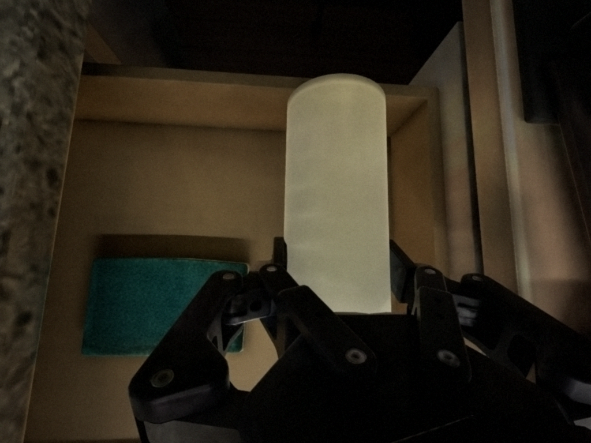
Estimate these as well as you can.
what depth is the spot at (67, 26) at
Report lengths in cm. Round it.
13 cm

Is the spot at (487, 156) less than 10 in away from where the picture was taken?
yes

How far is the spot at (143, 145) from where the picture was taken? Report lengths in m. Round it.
0.24 m

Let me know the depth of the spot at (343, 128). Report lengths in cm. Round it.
13 cm

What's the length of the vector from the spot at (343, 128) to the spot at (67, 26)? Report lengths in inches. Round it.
6 in

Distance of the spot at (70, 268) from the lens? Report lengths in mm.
220 mm

